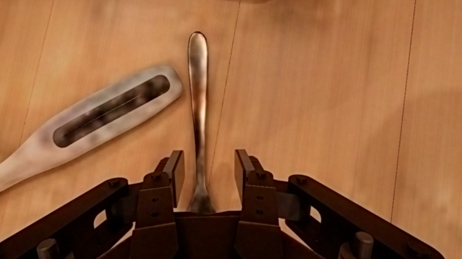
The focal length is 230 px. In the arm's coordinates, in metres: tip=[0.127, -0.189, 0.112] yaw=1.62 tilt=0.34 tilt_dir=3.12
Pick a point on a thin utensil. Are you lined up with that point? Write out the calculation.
Thin utensil: at (199, 72)
Where the gripper would land: (209, 163)
Gap right in the image ≈ -0.006 m
Gap up in the image ≈ 0.073 m
Image right, in the arm's axes = (cos(yaw), sin(yaw)) = (cos(1.62), sin(1.62)) = (-0.049, 0.999)
Image up, in the arm's axes = (-sin(yaw), cos(yaw)) = (-0.999, -0.049)
Move = gap right × image right + gap up × image up = -0.006 × (-0.049, 0.999) + 0.073 × (-0.999, -0.049) = (-0.073, -0.010) m
Goal = tip + move = (0.127, -0.189) + (-0.073, -0.010) = (0.054, -0.199) m
Distance to move = √((-0.073)² + (-0.010)²) = 0.074 m
Lined up (within 0.02 m)? 0.074 ≥ 0.02, so no
